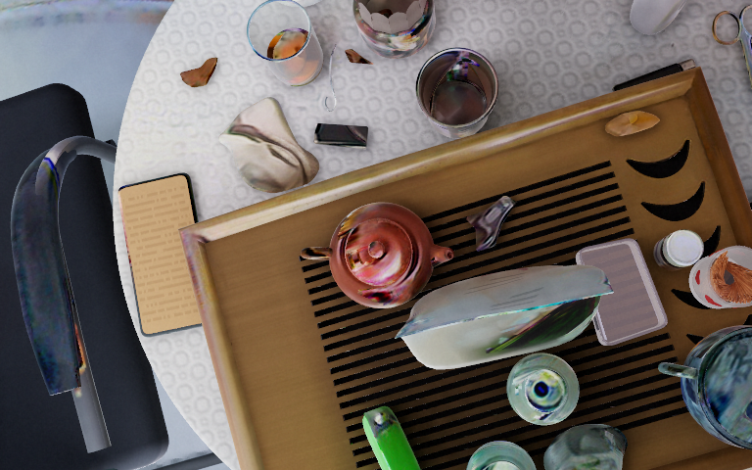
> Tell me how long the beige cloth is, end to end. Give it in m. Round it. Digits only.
0.09
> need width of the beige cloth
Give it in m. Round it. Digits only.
0.06
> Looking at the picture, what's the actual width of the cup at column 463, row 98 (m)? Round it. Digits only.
0.07
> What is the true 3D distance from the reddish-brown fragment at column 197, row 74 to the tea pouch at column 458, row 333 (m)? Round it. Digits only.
0.41
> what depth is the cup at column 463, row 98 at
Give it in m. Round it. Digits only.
0.80
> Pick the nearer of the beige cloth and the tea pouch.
tea pouch
